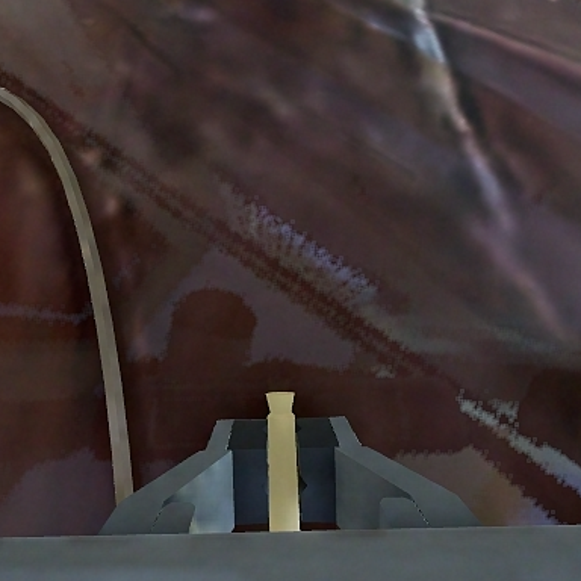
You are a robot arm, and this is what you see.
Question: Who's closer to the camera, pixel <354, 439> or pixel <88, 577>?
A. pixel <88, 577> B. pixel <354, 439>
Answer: A

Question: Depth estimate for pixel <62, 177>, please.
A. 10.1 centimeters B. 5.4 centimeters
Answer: A

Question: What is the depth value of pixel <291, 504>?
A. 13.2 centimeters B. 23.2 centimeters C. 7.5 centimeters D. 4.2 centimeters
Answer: C

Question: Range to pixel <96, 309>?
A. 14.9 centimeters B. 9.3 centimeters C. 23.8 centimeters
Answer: B

